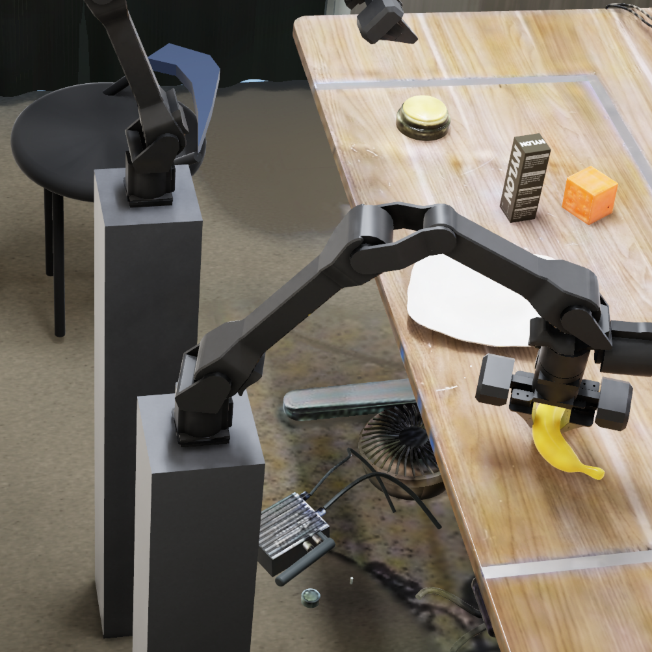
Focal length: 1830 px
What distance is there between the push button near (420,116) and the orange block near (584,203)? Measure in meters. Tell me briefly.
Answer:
That's roughly 0.30m.
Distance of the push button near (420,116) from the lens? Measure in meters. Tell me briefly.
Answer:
Roughly 2.80m.
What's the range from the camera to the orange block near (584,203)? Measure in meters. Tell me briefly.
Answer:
Its depth is about 2.67m.
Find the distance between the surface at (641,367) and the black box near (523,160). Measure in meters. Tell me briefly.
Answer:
I'd say 0.54m.
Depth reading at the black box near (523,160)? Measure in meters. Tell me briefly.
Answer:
2.59m or so.
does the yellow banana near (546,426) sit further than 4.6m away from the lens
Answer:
No
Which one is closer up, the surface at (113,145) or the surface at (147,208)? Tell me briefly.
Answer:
I'd say the surface at (147,208).
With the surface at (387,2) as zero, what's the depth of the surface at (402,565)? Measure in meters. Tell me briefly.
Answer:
The surface at (402,565) is 0.91m farther back.
